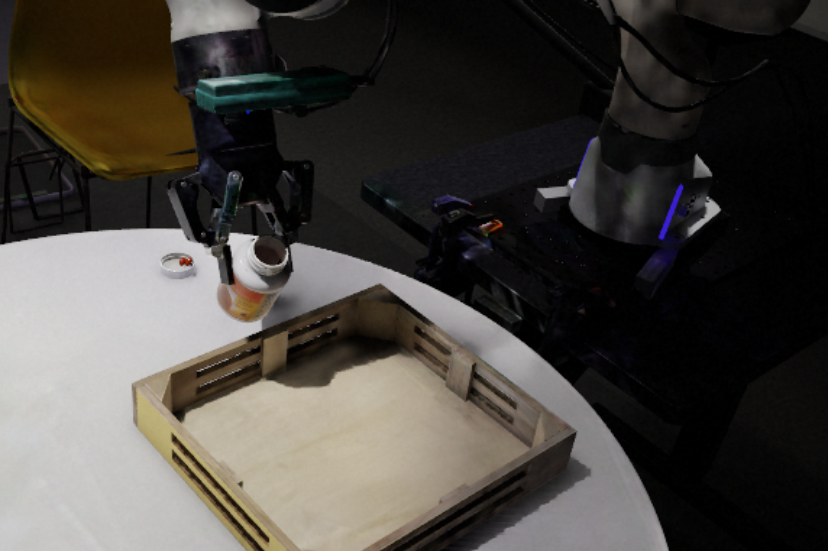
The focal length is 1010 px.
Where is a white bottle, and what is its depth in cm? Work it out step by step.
Pixel: (249, 271)
Endpoints: (233, 267), (280, 291)
Apparent size = √((280 − 233)² + (291 − 267)²) = 53 px
True size ≈ 4.9 cm
Distance = focal length × true size ÷ apparent size = 1010 × 4.9 ÷ 53 = 93.4 cm
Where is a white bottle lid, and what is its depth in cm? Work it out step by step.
Pixel: (168, 259)
Endpoints: (159, 265), (195, 265)
Apparent size = 195 − 159 = 36 px
True size ≈ 4.0 cm
Distance = focal length × true size ÷ apparent size = 1010 × 4.0 ÷ 36 = 112.2 cm
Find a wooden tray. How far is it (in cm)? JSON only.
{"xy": [377, 441], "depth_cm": 95.7}
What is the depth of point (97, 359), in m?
1.02
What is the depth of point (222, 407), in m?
0.97
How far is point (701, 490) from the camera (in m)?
2.17
